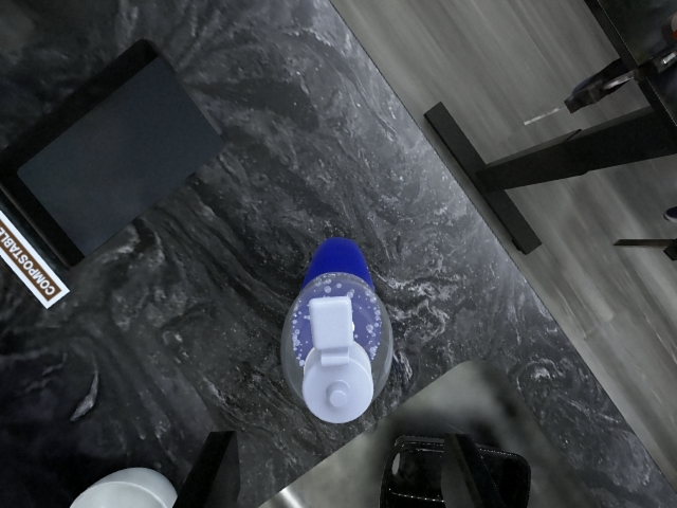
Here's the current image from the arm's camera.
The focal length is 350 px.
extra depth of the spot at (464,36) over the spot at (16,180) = 0.79 metres.
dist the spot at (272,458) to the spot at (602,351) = 1.41 metres.
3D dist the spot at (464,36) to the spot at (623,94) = 0.60 metres.
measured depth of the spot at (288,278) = 0.41 metres.
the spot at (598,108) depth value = 1.24 metres.
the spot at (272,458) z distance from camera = 0.43 metres.
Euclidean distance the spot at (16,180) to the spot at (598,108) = 1.60 metres.
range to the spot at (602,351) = 1.33 metres.
